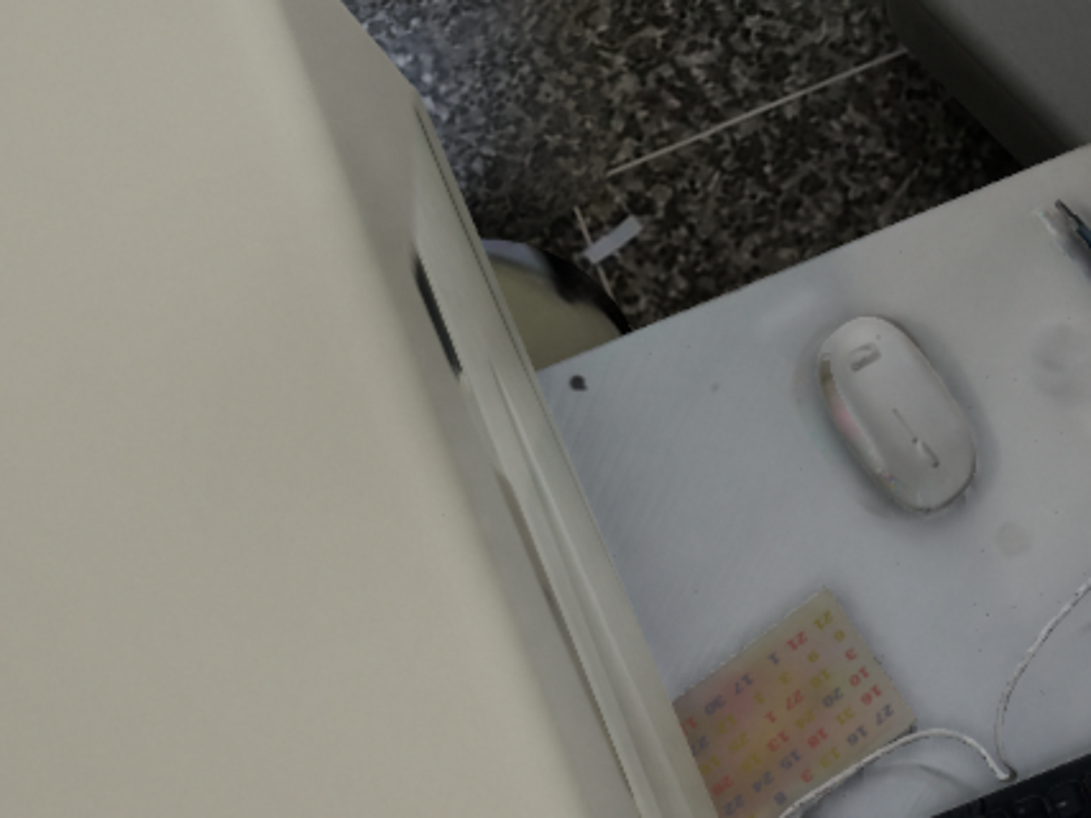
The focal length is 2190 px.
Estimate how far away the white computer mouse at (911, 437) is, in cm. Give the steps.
Actual size ≈ 10.4 cm
Edges: (839, 329), (953, 500)
Size in pixels = √((953 - 839)² + (500 - 329)²) = 206 px
Depth = focal length · actual size / size in pixels = 2190 · 10.4 / 206 = 110.6 cm
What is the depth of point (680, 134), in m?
2.109
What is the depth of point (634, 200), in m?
2.103
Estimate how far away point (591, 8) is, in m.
2.146
